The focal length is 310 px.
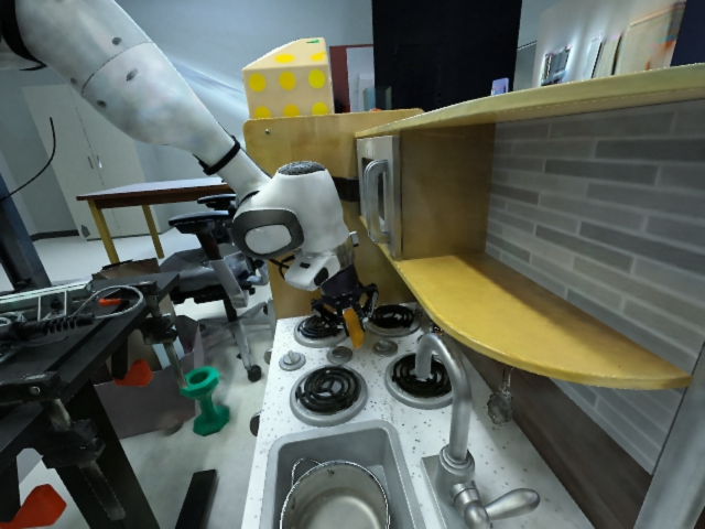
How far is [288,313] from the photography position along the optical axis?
0.791m

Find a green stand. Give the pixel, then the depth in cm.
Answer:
(204, 382), 111.6 cm

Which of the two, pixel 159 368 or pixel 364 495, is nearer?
pixel 364 495

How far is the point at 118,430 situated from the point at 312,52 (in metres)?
1.400

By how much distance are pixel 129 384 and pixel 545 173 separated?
2.687 feet

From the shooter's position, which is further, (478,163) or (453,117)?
(478,163)

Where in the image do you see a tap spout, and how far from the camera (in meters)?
[465,397], 0.311 meters

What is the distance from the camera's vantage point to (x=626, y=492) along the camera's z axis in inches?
11.55

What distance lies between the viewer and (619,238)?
24.6cm

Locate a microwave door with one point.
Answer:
[381,200]

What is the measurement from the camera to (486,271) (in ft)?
1.259

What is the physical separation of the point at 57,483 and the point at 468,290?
146.4cm

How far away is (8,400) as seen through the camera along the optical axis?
352 millimetres

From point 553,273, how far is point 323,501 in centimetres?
42.4

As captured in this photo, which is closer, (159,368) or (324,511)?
(324,511)

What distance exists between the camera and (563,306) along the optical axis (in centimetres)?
29.6

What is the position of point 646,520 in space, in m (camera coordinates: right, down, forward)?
(0.227, 0.198, 0.243)

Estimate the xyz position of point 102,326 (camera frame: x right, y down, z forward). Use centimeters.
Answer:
(-42.5, 10.6, 53.5)

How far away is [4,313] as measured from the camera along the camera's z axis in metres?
0.528

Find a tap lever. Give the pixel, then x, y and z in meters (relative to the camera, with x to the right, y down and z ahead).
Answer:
[481,518], at (0.127, 0.249, 0.307)

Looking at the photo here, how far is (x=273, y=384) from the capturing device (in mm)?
578
